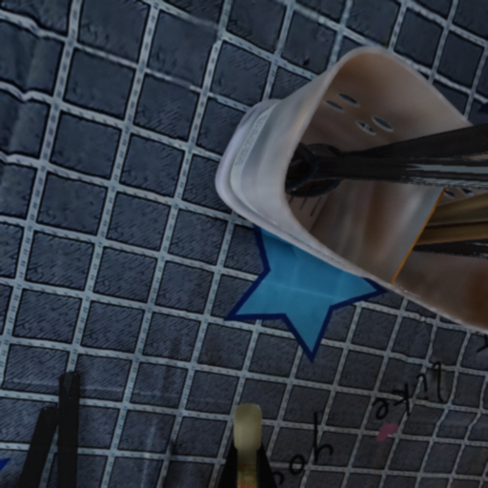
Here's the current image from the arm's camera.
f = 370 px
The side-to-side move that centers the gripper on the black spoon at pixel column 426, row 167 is 3.4 in right.
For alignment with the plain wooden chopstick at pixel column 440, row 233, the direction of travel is right.
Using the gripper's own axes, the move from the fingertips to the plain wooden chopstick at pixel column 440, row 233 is 4.4 in right, 0.7 in up and 4.5 in forward.
